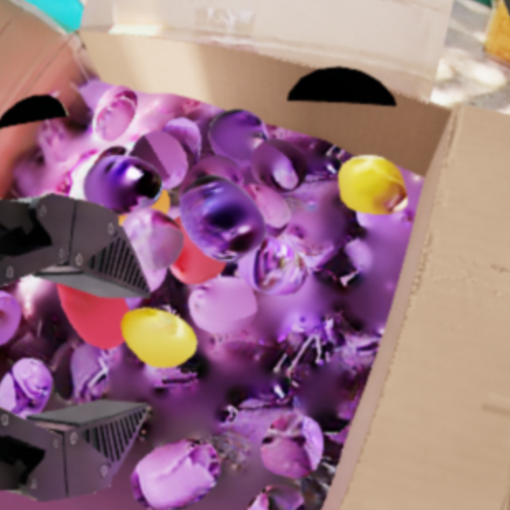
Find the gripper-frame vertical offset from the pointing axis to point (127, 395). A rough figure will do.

1 inch down.

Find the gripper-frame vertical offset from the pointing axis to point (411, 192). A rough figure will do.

4 inches up.

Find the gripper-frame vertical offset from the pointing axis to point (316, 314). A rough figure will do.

1 inch up.

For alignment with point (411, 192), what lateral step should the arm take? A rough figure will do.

7 inches to the right.

